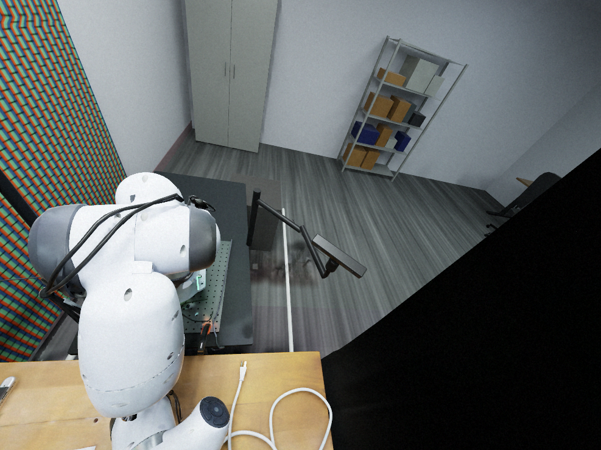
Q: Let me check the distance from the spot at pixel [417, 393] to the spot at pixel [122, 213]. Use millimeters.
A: Around 624 mm.
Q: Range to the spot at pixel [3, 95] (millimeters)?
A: Around 860 mm.
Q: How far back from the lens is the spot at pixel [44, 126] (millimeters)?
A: Around 1032 mm.
